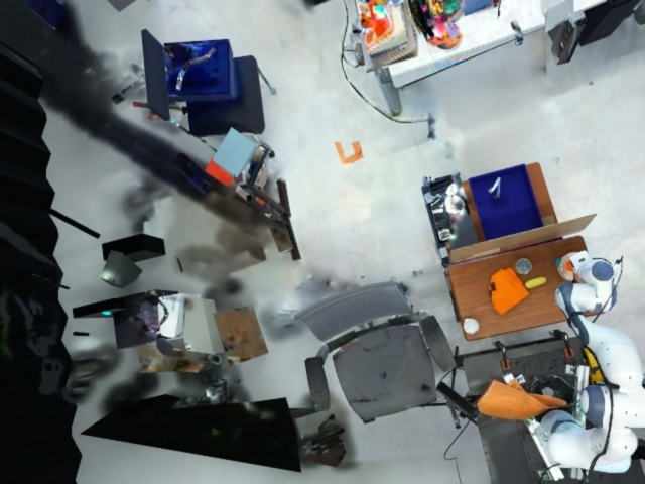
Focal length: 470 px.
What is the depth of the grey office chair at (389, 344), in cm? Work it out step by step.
Real size ≈ 65.7 cm
Opposite edges: (306, 371), (441, 328)
Size in pixels = √((441 − 306)² + (371 − 328)²) = 142 px
Depth = focal length × real size ÷ size in pixels = 470 × 65.7 ÷ 142 = 217.5 cm
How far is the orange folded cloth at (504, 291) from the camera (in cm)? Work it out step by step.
Real size ≈ 15.8 cm
Opposite edges: (493, 275), (514, 305)
Size in pixels = √((514 − 493)² + (305 − 275)²) = 37 px
Depth = focal length × real size ÷ size in pixels = 470 × 15.8 ÷ 37 = 200.7 cm
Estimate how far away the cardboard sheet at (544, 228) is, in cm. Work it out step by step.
Real size ≈ 60.7 cm
Opposite edges: (451, 253), (596, 215)
Size in pixels = √((596 − 451)² + (253 − 215)²) = 150 px
Depth = focal length × real size ÷ size in pixels = 470 × 60.7 ÷ 150 = 190.2 cm
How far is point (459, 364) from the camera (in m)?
2.766
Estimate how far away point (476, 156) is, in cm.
297.2
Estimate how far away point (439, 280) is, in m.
2.902
